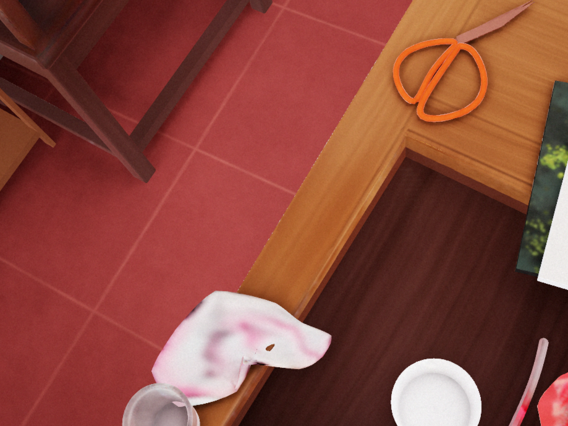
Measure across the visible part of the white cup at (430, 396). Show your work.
True size ≈ 7.5 cm
Opposite edges: (391, 396), (480, 396)
Apparent size = 480 - 391 = 89 px
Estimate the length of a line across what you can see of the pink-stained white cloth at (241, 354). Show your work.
True size ≈ 10.2 cm
Opposite edges: (212, 401), (274, 302)
Apparent size = √((274 - 212)² + (401 - 302)²) = 117 px
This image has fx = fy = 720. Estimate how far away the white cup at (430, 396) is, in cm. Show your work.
Depth = focal length · true size / apparent size = 720 · 7.5 / 89 = 60.7 cm
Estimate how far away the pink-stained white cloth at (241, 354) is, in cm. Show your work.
Depth = focal length · true size / apparent size = 720 · 10.2 / 117 = 62.8 cm
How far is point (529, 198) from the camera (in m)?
0.661
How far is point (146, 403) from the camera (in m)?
0.607
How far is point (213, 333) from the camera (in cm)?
64.6
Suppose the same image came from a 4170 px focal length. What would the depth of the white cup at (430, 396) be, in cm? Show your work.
Depth = focal length · true size / apparent size = 4170 · 7.5 / 89 = 351.4 cm
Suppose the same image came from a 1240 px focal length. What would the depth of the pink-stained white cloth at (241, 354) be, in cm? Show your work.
Depth = focal length · true size / apparent size = 1240 · 10.2 / 117 = 108.1 cm
